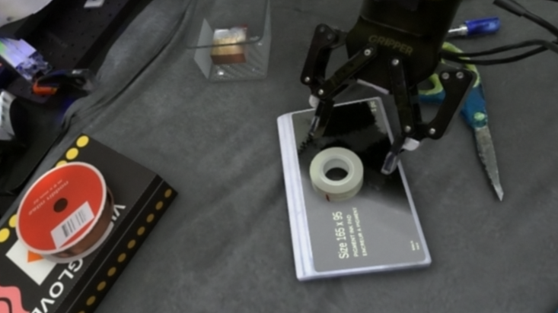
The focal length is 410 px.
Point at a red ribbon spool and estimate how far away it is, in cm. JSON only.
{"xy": [67, 194], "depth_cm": 41.9}
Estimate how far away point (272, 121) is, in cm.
50.8
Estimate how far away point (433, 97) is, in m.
0.458
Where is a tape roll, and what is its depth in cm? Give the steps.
Position in the image: (345, 189)
Edge pixels: (336, 147), (336, 201)
Size in the image = 201 - 147 = 54 px
True size ~ 5.6 cm
Distance from the camera = focal length * true size / size in the image = 410 * 5.6 / 54 = 42.5 cm
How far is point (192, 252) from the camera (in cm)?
44.1
